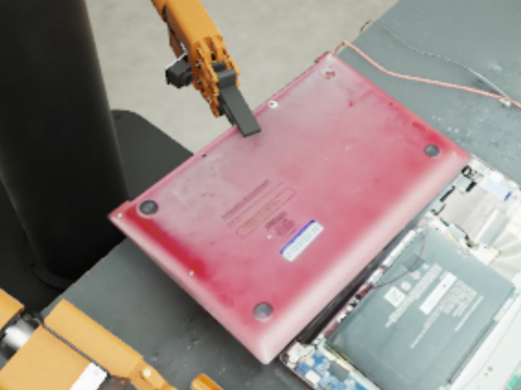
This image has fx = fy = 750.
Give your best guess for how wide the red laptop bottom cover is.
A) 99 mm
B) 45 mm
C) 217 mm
C
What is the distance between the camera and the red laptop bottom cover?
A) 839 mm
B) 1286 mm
A
